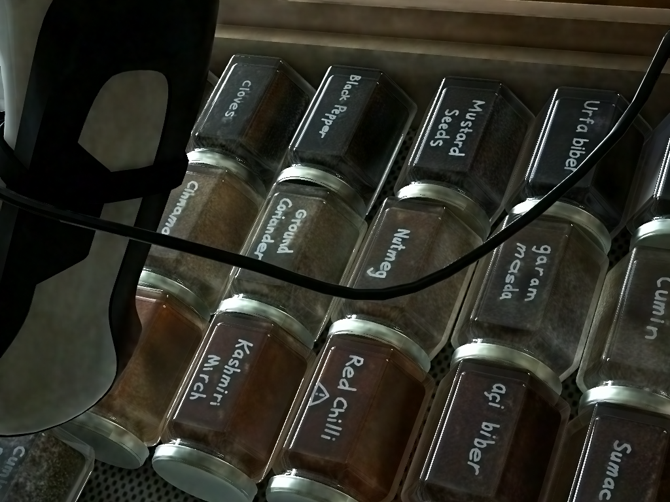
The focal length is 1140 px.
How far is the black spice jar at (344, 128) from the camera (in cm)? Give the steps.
Real span ≈ 6.8 cm
Opposite edges: (306, 110), (397, 154)
Span in pixels = √((397 − 306)² + (154 − 110)²) = 101 px
Depth = focal length × real span / span in pixels = 1140 × 6.8 / 101 = 76.8 cm
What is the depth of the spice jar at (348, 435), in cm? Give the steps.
Real span ≈ 8.7 cm
Opposite edges: (330, 486), (382, 343)
Span in pixels = √((382 − 330)² + (486 − 343)²) = 152 px
Depth = focal length × real span / span in pixels = 1140 × 8.7 / 152 = 65.2 cm
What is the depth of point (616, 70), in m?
0.701
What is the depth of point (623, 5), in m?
1.876
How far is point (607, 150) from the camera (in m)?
0.452
